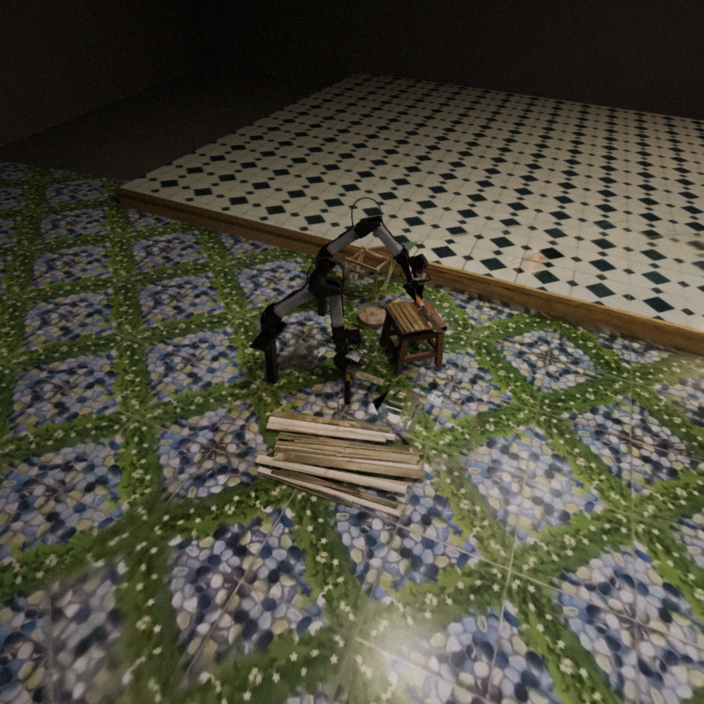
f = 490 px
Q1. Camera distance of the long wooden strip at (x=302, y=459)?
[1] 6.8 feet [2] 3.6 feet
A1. [1] 6.8 feet

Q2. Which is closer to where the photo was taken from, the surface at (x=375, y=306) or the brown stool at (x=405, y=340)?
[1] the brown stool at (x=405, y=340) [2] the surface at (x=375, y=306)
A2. [1] the brown stool at (x=405, y=340)

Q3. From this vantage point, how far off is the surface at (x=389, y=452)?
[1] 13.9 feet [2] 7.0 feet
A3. [2] 7.0 feet

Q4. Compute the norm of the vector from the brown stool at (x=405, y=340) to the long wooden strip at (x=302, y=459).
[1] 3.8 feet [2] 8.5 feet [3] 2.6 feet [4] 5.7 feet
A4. [3] 2.6 feet

